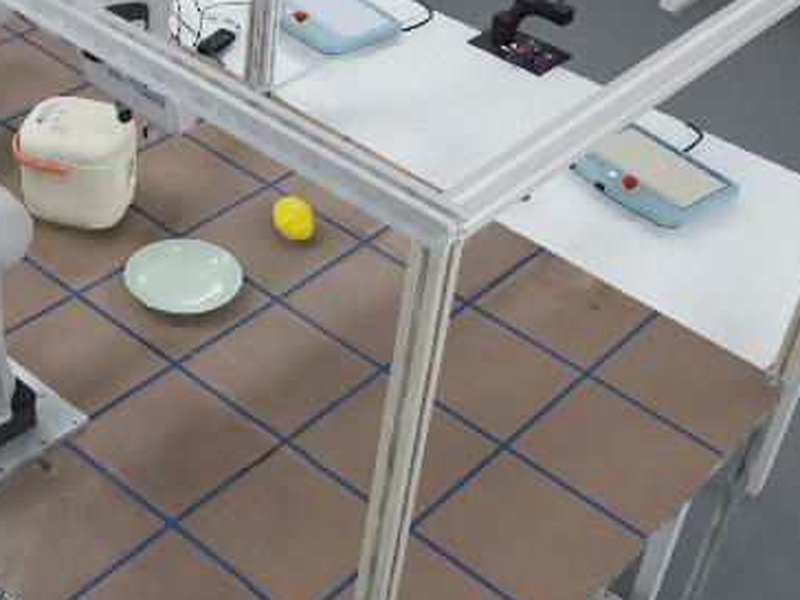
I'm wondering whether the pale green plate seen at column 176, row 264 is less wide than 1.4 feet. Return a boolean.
True
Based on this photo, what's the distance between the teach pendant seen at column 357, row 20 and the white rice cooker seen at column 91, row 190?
4 feet
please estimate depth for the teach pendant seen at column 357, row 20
11 feet
